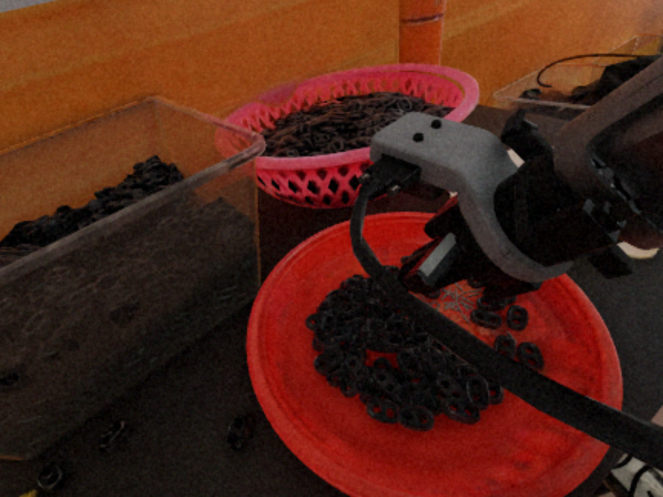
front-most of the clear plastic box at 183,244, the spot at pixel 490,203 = The spot at pixel 490,203.
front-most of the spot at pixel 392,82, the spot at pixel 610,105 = The spot at pixel 610,105.
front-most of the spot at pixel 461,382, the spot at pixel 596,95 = The spot at pixel 461,382.
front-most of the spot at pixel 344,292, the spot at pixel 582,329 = The spot at pixel 582,329.
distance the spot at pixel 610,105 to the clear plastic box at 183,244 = 22.3 centimetres.
